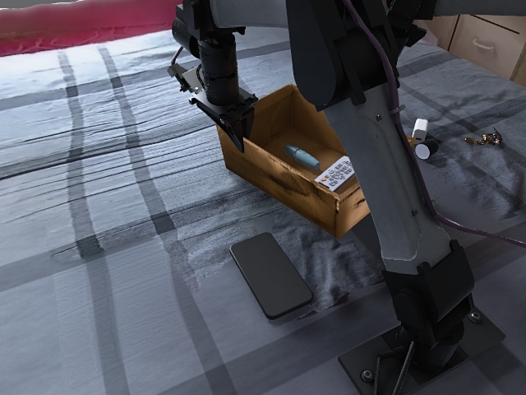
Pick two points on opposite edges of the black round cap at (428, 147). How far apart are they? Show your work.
Actual size: about 4.8 cm
Edges: (416, 154), (437, 143)
Apparent size = sqrt((437 - 416)^2 + (154 - 143)^2) = 24 px
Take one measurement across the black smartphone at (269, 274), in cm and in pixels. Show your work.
Actual size: about 7.9 cm
Edges: (249, 286), (291, 262)
Apparent size = sqrt((291 - 249)^2 + (286 - 262)^2) = 48 px
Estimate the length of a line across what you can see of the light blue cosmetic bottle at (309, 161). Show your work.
Actual size: about 6.3 cm
Edges: (294, 152), (319, 167)
Apparent size = sqrt((319 - 294)^2 + (167 - 152)^2) = 29 px
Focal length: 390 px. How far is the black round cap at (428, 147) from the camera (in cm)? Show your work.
Distance from the camera = focal length * actual size / apparent size = 390 * 4.8 / 24 = 78.0 cm
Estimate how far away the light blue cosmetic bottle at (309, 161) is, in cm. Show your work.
Distance from the camera = focal length * actual size / apparent size = 390 * 6.3 / 29 = 84.7 cm
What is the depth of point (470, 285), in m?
0.430
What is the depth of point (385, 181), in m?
0.400
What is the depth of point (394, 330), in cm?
51.6
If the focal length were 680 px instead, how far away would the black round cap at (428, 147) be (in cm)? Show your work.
Distance from the camera = focal length * actual size / apparent size = 680 * 4.8 / 24 = 136.0 cm
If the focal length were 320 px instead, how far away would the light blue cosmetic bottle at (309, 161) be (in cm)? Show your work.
Distance from the camera = focal length * actual size / apparent size = 320 * 6.3 / 29 = 69.5 cm
